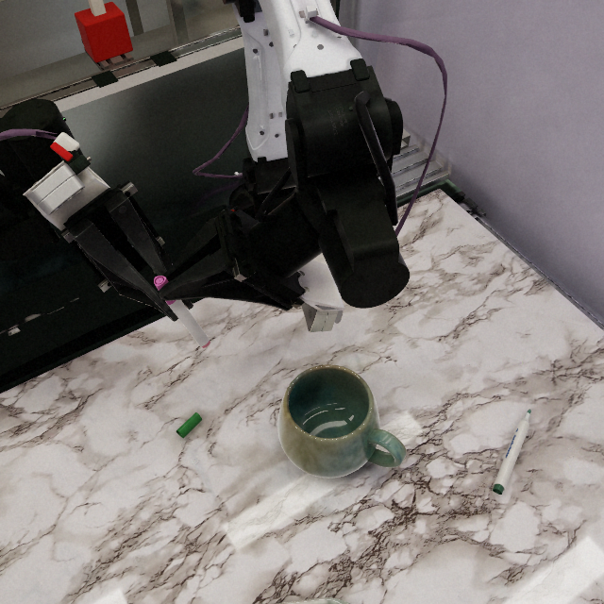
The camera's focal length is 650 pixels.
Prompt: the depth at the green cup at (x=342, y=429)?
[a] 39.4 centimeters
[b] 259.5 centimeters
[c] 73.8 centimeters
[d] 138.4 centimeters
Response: c

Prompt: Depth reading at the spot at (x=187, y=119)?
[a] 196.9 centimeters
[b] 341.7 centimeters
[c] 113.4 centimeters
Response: c

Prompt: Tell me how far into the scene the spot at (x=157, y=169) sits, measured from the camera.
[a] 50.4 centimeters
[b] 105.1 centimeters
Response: b

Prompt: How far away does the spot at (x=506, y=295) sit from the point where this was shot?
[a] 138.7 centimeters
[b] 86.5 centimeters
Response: b

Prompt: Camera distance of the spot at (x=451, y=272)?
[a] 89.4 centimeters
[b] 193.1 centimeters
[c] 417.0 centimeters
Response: a

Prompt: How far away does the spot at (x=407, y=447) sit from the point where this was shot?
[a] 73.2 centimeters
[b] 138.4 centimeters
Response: a

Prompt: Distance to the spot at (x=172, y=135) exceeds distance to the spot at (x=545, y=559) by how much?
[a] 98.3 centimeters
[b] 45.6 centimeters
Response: b

